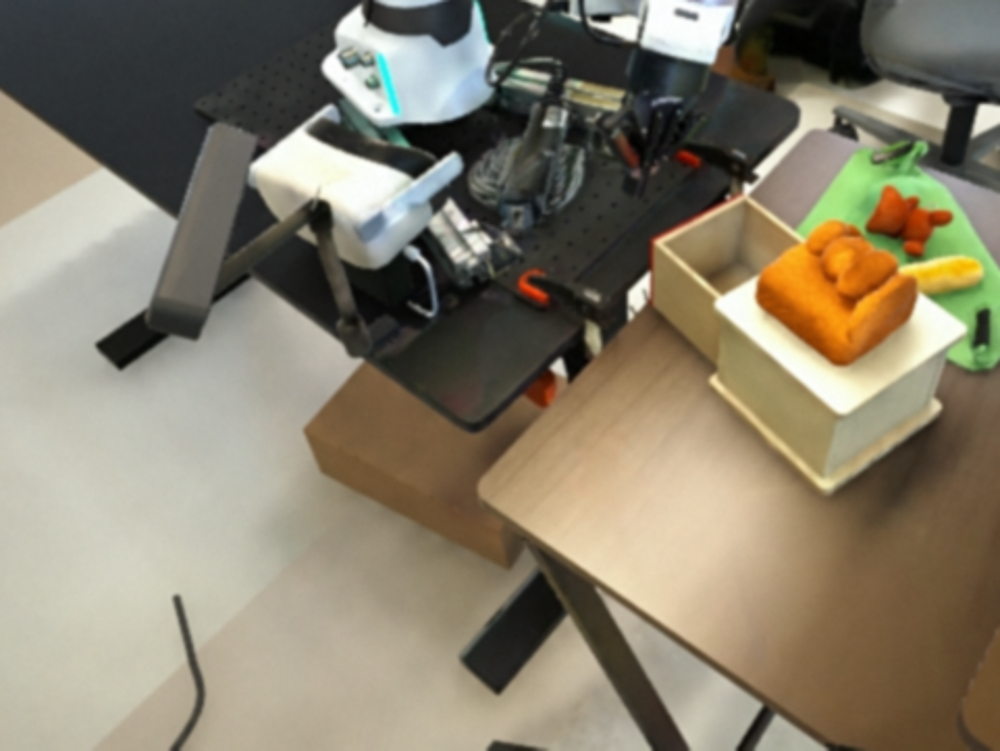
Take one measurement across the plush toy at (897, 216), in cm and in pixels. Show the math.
True span ~ 6.5 cm
Opposite edges: (875, 205), (933, 235)
Apparent span = sqrt((933 - 875)**2 + (235 - 205)**2) = 65 px
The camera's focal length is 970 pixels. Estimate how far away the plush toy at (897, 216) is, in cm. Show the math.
Depth = focal length * true span / apparent span = 970 * 6.5 / 65 = 97.0 cm
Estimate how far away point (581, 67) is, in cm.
127.8
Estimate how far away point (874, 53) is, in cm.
164.8
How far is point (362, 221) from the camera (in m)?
0.863
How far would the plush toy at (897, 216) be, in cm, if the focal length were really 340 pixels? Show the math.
Depth = focal length * true span / apparent span = 340 * 6.5 / 65 = 34.0 cm
